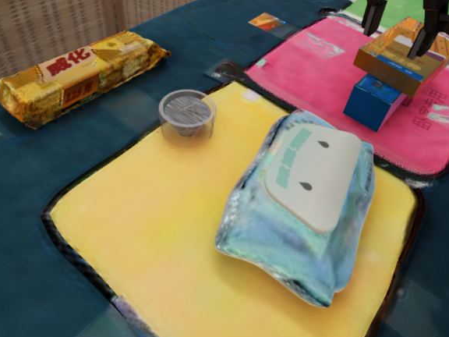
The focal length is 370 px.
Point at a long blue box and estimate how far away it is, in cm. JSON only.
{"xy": [369, 93], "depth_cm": 44.7}
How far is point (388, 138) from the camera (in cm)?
46.5
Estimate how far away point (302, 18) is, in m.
0.68
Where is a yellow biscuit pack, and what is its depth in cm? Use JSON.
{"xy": [127, 55], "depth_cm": 45.9}
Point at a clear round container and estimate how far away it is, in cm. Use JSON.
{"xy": [195, 140], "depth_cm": 40.1}
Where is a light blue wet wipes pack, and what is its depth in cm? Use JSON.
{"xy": [298, 203], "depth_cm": 30.7}
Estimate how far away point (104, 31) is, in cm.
103.3
